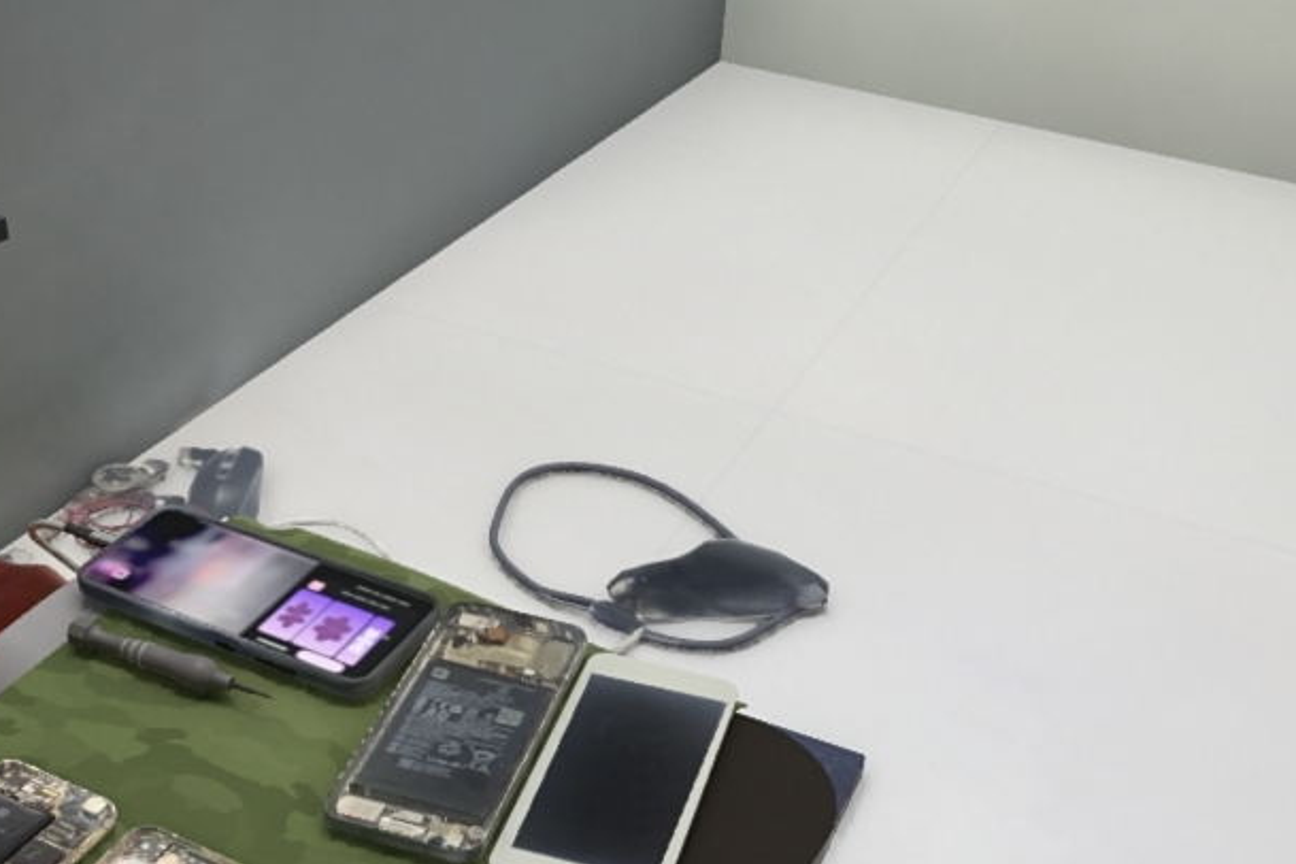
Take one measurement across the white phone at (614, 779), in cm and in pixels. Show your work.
Actual size ≈ 7.4 cm
Opposite edges: (542, 753), (695, 810)
Size in the image = √((695 − 542)² + (810 − 753)²) = 163 px
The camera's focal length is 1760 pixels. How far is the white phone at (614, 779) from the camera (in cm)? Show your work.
Distance from the camera = focal length × actual size ÷ size in the image = 1760 × 7.4 ÷ 163 = 79.9 cm
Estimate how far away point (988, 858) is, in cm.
119.3
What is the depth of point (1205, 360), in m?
1.807
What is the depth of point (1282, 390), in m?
1.760
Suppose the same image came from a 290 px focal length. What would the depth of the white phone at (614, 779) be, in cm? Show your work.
Distance from the camera = focal length × actual size ÷ size in the image = 290 × 7.4 ÷ 163 = 13.2 cm
